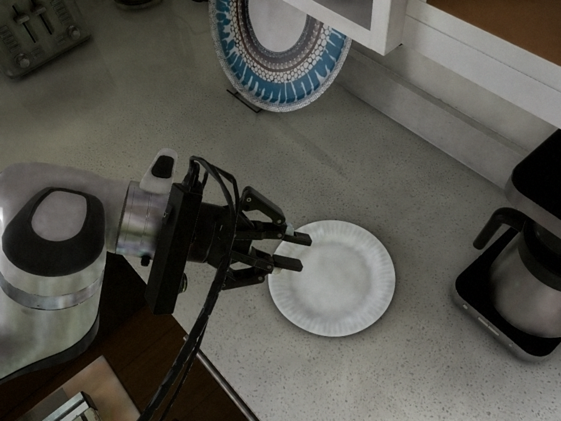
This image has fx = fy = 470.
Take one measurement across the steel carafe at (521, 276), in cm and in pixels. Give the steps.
Real size ≈ 21.0 cm
Edge pixels: (500, 207), (541, 337)
Size in pixels = sqrt((541 - 500)^2 + (337 - 207)^2) = 136 px
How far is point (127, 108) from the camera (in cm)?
116.2
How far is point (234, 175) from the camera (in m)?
1.016
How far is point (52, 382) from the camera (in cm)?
172.6
